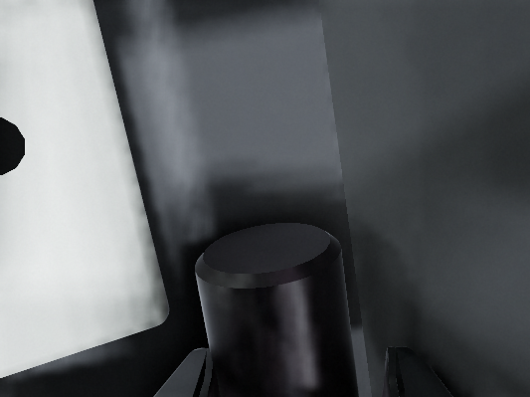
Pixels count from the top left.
<question>whats the distance to the point at x=373, y=204 from the gripper fingers
[m] Reply in plain English.</question>
<answer>I estimate 0.027 meters.</answer>
<question>How far is the point at x=393, y=129 from my fingertips? [m] Reply in plain English.</question>
<answer>Something like 0.038 meters.</answer>
<question>How far are the pincers' tips from the point at x=394, y=131? [m] Reply in plain English.</question>
<answer>Close to 0.038 meters.</answer>
